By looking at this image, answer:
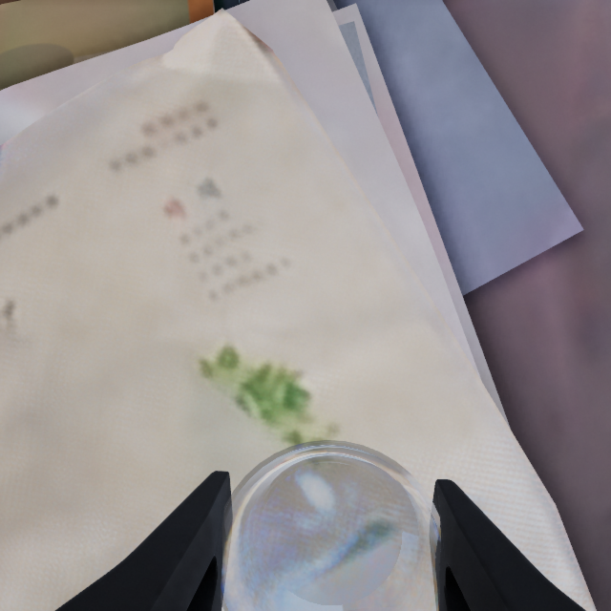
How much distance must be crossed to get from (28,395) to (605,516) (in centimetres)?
21.1

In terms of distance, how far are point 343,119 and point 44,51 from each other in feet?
0.385

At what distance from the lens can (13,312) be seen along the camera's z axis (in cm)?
19.9

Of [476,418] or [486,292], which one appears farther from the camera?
[486,292]

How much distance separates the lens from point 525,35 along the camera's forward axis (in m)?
0.216

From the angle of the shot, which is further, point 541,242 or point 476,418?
point 541,242

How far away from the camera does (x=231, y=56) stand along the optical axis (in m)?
0.196

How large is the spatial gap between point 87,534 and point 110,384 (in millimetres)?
51

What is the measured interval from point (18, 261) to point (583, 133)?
0.212 metres

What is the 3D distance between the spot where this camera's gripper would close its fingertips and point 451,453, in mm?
87

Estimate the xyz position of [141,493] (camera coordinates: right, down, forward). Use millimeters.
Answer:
(-56, 64, 193)

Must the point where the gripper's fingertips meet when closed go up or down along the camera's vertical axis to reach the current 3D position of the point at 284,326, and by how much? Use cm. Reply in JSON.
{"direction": "up", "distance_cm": 3.0}

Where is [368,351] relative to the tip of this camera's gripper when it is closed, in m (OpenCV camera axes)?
(0.016, -0.022, 0.078)

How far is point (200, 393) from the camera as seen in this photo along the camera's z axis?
19.3 centimetres

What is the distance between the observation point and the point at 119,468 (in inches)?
7.66

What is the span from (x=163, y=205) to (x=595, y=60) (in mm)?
170

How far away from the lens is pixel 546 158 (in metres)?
0.213

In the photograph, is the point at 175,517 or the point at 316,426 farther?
the point at 316,426

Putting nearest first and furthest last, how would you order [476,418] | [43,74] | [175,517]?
[175,517] → [476,418] → [43,74]

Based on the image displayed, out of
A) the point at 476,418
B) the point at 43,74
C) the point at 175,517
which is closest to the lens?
the point at 175,517

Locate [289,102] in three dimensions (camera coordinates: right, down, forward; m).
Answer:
(-0.005, -0.070, 0.196)

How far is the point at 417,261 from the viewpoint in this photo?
7.55 inches

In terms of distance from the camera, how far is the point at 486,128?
212mm

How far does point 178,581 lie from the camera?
7.4 centimetres

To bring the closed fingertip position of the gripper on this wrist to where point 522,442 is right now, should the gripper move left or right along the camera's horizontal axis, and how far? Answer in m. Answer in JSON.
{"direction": "right", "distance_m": 0.075}

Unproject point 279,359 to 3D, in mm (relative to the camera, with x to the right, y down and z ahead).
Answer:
(-9, 18, 190)

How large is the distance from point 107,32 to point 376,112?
10.6 cm
